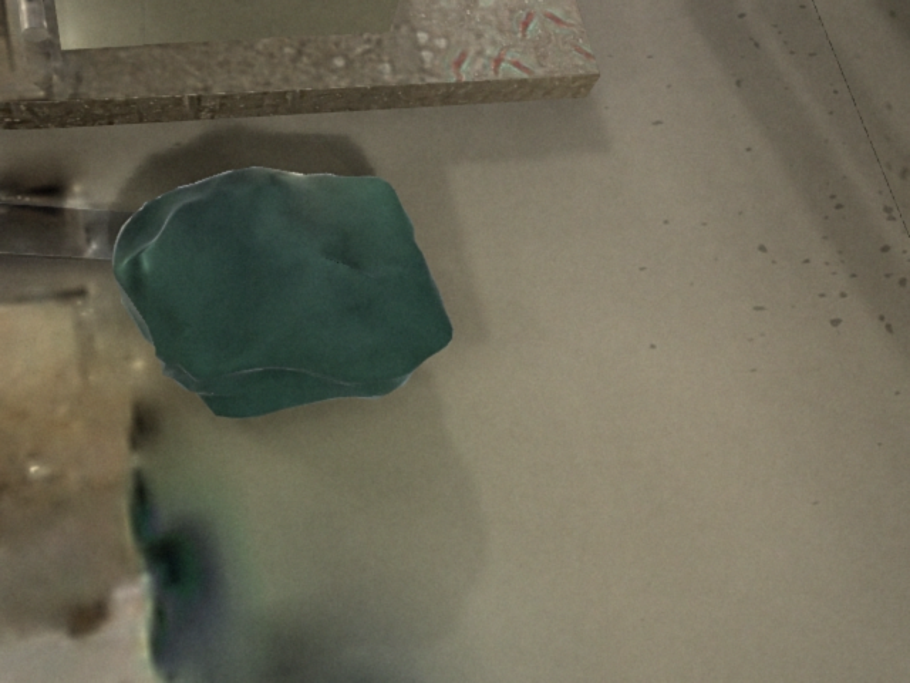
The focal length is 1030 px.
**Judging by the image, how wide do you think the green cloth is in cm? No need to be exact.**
13 centimeters

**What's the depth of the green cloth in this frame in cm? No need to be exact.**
44 centimeters

